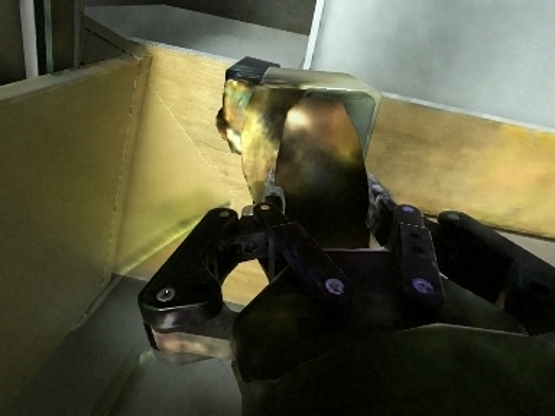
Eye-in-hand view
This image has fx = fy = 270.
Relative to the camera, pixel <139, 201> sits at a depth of 24.4 in.
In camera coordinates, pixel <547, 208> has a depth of 18.4 in.
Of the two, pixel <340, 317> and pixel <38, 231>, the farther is pixel <38, 231>.
